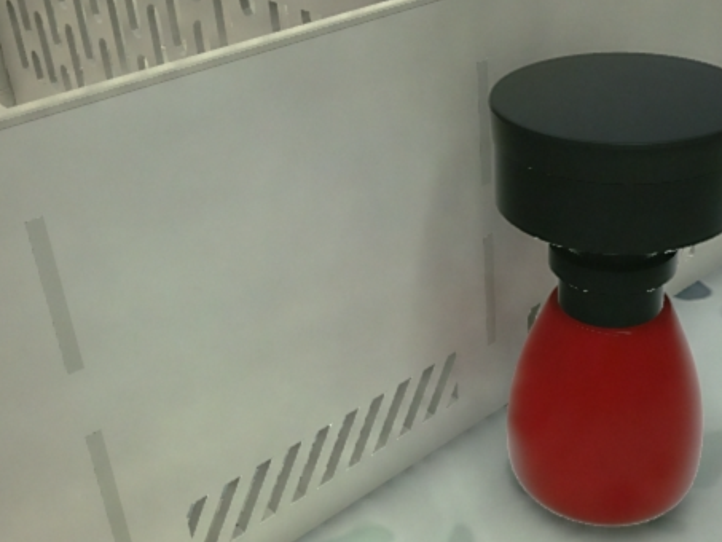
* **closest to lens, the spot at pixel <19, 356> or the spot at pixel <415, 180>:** The spot at pixel <19, 356>.
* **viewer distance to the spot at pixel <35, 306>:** 12.8 cm.
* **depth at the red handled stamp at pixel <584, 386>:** 15.9 cm.
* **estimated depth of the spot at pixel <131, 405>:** 14.3 cm.
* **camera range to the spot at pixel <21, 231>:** 12.3 cm.
